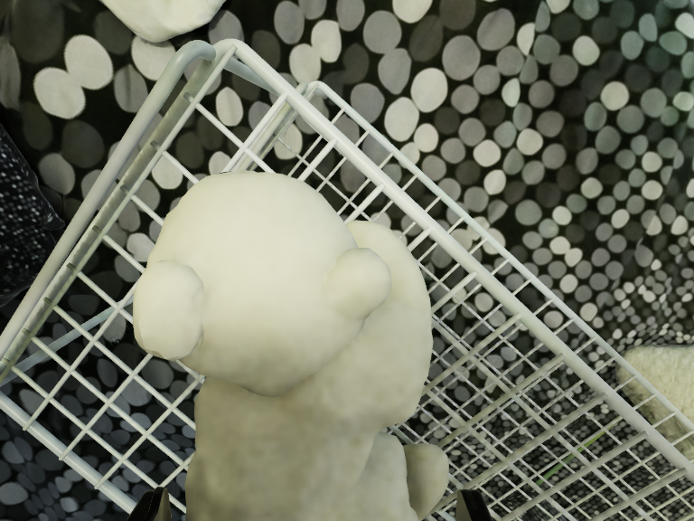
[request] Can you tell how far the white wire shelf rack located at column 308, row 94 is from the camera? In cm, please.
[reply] 35.3 cm
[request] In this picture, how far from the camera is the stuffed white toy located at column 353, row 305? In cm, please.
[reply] 13.2 cm
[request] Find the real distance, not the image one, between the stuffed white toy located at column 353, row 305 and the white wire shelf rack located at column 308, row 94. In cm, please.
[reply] 26.9 cm
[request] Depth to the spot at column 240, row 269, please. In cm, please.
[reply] 11.9 cm
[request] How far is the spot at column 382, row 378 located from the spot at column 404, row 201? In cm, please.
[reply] 7.5 cm
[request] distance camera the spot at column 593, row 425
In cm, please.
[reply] 59.3 cm
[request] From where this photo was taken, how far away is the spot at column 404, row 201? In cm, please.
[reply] 18.0 cm
